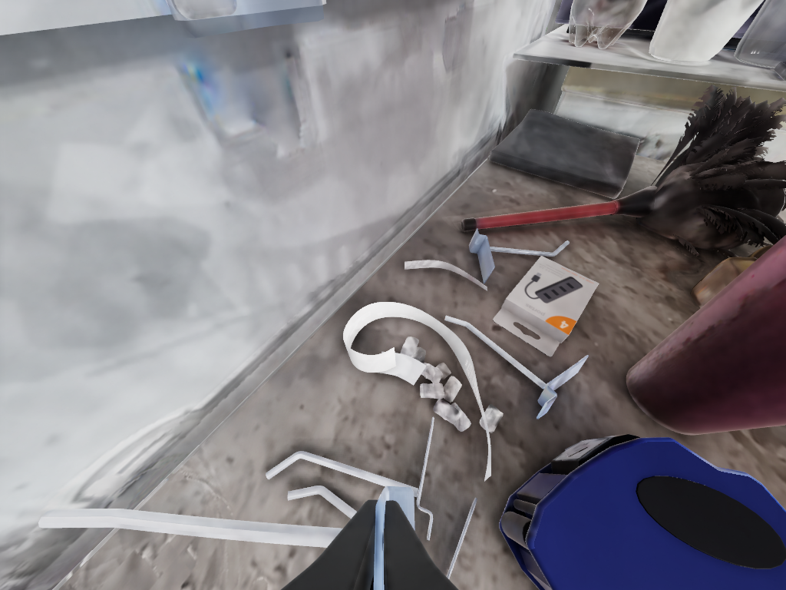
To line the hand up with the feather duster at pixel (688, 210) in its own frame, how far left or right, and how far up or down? 32.8 cm to the right, 16.2 cm up
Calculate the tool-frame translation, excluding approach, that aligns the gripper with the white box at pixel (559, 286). 16.5 cm to the right, 7.5 cm up
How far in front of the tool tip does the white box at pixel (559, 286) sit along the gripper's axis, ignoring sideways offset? approximately 19.0 cm
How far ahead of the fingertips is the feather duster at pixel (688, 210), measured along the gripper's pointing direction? approximately 22.2 cm
